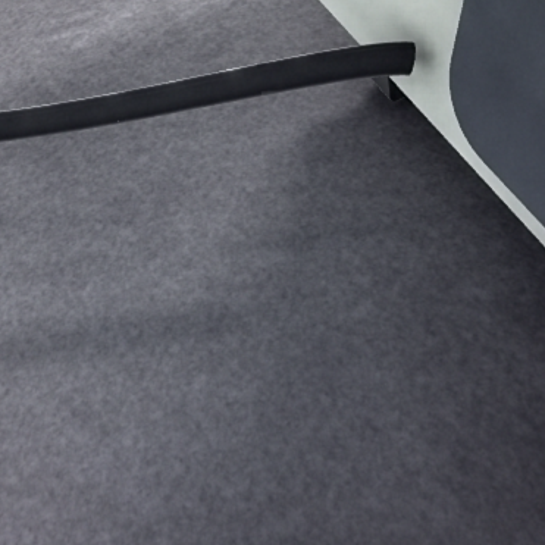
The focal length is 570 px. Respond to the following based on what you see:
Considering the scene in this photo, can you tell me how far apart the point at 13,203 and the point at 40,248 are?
22mm

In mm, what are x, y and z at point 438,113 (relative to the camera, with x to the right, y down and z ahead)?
(40, -38, 139)

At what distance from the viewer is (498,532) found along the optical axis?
125 millimetres

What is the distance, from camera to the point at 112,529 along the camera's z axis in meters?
0.13

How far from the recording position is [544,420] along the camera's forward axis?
0.14 meters

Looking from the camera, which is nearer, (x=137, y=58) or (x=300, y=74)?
(x=300, y=74)

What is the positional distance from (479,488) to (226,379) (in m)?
0.06

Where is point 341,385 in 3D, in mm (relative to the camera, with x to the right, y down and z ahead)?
(17, 28, 143)

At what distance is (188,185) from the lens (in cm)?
17.8

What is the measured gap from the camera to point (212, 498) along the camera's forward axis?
0.13 metres

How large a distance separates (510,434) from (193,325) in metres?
0.08

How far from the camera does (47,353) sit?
0.15 meters

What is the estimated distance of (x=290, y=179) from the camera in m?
0.17

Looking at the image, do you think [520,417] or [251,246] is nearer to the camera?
[520,417]

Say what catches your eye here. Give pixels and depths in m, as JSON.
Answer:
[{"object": "black power cord", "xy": [307, 72], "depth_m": 0.130}]

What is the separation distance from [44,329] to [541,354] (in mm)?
130

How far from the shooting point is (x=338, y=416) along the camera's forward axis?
0.14 metres

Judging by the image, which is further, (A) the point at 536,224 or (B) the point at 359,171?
(B) the point at 359,171
